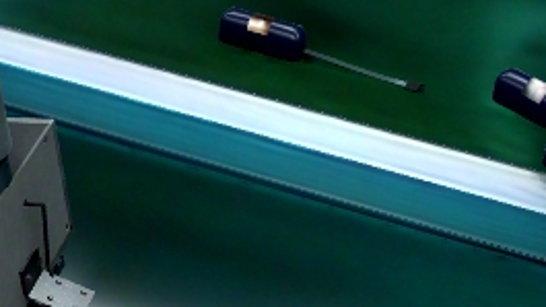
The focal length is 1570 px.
the spot at pixel column 441, row 211 z distance from camera - 135 cm
the spot at pixel column 507, row 7 z distance from camera - 160 cm
the spot at pixel column 388, row 240 z distance from camera - 133 cm
the spot at pixel column 421, row 64 z distance from camera - 153 cm
the spot at pixel column 266, row 188 z distance from camera - 138 cm
